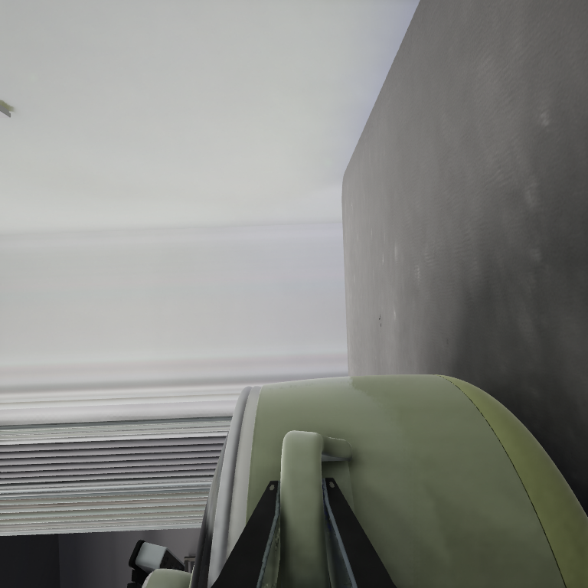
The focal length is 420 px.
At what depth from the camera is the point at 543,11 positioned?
0.185 meters

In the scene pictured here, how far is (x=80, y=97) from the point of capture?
19.49 inches

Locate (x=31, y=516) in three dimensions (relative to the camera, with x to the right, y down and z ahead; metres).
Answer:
(-0.982, 0.830, 1.554)

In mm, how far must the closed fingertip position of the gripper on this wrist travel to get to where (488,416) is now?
94

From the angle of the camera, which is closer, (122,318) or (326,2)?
(326,2)

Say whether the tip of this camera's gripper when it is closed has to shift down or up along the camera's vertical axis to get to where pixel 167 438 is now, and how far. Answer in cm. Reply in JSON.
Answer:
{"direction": "down", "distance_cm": 49.4}

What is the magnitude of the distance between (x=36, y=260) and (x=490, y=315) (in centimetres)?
154.7

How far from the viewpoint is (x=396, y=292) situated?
45.8 cm

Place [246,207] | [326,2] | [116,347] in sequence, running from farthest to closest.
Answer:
[116,347], [246,207], [326,2]

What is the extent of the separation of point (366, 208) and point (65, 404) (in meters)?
1.330

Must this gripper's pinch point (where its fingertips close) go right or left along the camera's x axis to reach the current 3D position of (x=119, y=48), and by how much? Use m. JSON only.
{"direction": "left", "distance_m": 0.171}

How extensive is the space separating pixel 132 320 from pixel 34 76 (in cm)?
106.5

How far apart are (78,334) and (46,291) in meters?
0.185

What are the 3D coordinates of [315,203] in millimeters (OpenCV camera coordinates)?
(56, -242, 1111)

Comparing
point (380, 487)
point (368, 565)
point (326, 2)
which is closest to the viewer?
point (368, 565)

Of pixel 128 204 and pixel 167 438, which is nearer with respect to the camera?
pixel 128 204

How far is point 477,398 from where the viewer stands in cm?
19.1

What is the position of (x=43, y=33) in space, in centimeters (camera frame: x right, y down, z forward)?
(-22.6, -23.5, 37.6)

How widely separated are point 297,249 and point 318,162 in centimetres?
66.6

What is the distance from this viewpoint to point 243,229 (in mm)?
1429

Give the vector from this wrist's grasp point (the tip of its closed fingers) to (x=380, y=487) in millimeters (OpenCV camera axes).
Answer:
(28, 9, 20)

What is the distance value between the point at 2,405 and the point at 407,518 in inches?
67.11

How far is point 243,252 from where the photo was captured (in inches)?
56.24

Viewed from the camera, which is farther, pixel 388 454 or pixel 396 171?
pixel 396 171

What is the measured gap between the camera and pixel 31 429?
158.3cm

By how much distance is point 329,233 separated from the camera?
56.36 inches

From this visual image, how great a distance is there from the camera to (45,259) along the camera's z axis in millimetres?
1422
